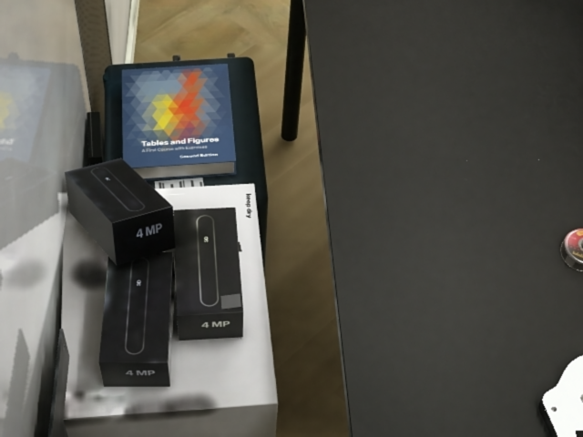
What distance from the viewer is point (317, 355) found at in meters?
2.306

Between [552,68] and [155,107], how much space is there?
720 mm

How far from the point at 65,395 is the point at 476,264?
0.641 m

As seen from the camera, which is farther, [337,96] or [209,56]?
[209,56]

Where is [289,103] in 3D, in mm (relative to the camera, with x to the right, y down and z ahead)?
(-5, -272, 2551)

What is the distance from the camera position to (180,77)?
6.729 feet

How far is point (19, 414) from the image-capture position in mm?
1444

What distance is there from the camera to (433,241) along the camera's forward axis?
1.571 m

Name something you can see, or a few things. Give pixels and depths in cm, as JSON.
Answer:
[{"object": "blue book", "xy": [176, 141], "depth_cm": 196.4}, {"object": "black box", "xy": [133, 364], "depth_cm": 158.1}]

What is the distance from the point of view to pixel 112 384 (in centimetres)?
162.8

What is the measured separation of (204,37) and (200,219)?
122.8cm

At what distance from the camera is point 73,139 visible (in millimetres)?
1897

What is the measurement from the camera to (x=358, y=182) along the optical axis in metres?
1.631

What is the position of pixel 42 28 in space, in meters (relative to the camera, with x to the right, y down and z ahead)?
(-0.366, -0.279, 1.588)

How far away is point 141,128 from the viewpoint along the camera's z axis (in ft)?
6.494

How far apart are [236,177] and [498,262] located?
600 millimetres

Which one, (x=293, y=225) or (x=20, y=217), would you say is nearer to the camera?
(x=20, y=217)

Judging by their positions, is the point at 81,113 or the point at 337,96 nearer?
the point at 337,96
